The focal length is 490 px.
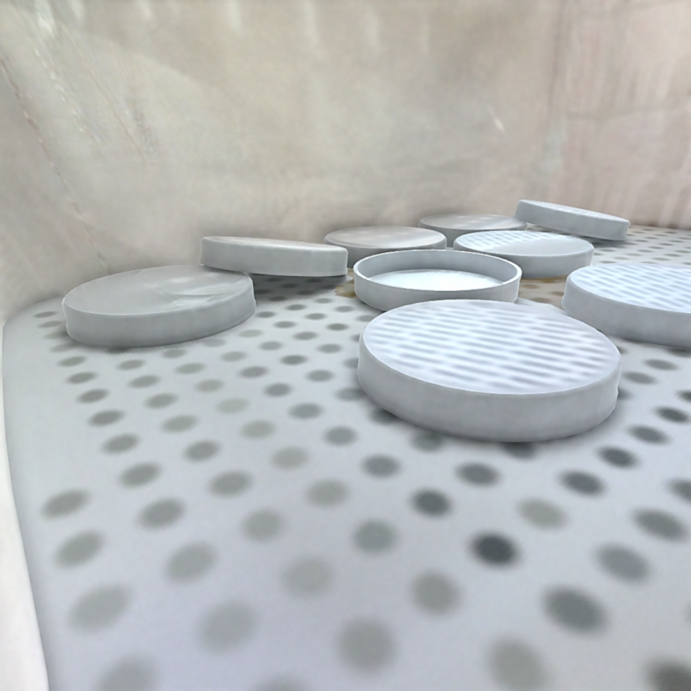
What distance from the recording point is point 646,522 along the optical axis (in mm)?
108

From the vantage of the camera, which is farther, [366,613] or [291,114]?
[291,114]

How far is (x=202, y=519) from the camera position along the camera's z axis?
11.1 centimetres

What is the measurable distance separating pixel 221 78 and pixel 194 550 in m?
0.28

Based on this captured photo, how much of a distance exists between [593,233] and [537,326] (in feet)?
0.76

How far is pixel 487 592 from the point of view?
9.2 cm

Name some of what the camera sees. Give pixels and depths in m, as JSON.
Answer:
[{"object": "lid", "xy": [604, 231], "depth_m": 0.365}]

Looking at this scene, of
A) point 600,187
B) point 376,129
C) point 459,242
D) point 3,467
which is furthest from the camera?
point 600,187

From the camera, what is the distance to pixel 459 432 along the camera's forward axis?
0.14 metres

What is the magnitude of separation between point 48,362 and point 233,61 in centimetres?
20.9

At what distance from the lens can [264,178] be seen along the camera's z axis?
32.6 cm

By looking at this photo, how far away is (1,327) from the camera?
8.89 inches

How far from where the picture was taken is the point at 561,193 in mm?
504

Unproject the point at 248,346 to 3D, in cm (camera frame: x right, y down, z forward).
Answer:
(-4.0, 0.0, 20.3)

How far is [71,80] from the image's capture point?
25.1 cm

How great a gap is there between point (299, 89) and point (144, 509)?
29.6cm

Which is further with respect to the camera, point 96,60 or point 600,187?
point 600,187

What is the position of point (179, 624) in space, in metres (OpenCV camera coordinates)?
(-0.030, 0.050, 0.087)
